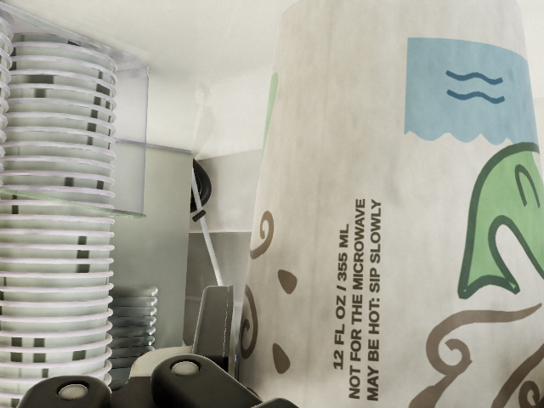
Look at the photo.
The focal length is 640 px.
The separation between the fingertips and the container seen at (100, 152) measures 30.4 cm.
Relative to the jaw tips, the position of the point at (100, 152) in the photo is higher.
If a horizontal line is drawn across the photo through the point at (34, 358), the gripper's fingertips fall above it.
